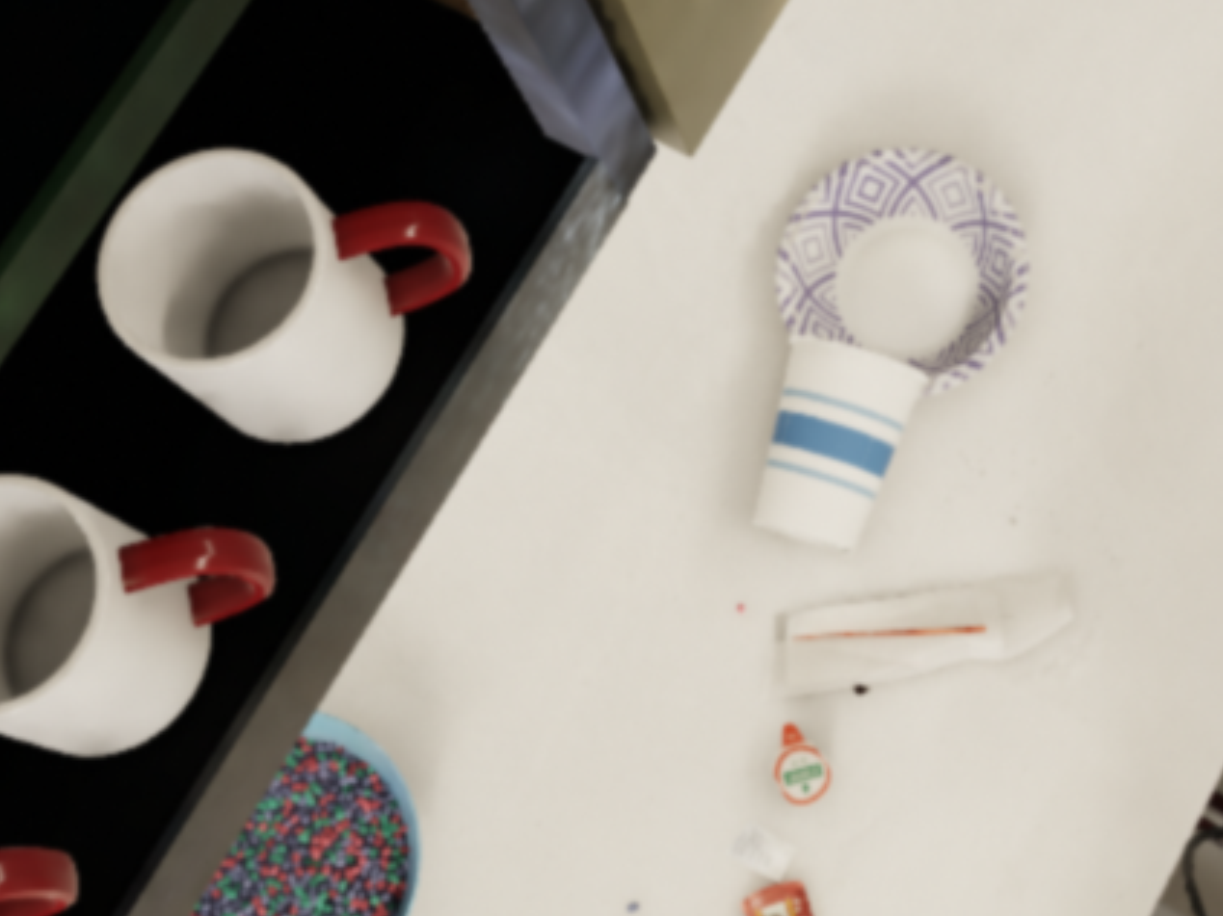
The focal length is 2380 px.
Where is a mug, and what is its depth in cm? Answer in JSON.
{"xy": [13, 637], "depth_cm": 80.1}
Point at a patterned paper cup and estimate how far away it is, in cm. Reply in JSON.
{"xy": [834, 472], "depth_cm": 140.2}
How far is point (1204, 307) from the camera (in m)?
1.489
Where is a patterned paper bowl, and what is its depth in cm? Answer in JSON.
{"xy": [857, 235], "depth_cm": 152.3}
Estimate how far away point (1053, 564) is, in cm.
144.0
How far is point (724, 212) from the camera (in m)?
1.544
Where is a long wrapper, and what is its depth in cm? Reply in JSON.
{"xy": [967, 614], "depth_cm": 142.2}
